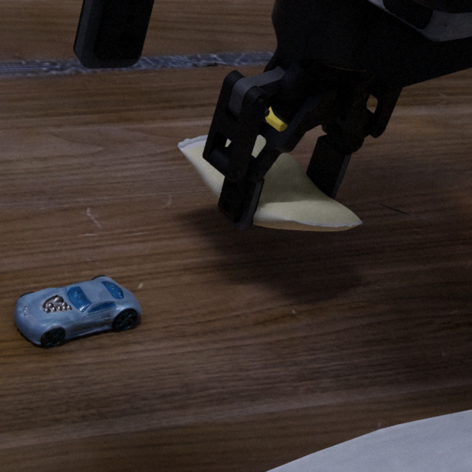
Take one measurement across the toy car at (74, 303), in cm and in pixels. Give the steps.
Real span ≈ 3.0 cm
Edge pixels: (70, 284), (82, 335)
Span in the image = √((82 − 70)² + (335 − 284)²) = 52 px
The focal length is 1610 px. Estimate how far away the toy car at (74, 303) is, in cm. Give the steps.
Depth = focal length × real span ÷ span in the image = 1610 × 3.0 ÷ 52 = 92.9 cm
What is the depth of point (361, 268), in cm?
102.3
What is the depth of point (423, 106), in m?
1.219
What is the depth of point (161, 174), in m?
1.059
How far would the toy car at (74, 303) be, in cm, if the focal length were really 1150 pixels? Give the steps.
Depth = focal length × real span ÷ span in the image = 1150 × 3.0 ÷ 52 = 66.3 cm
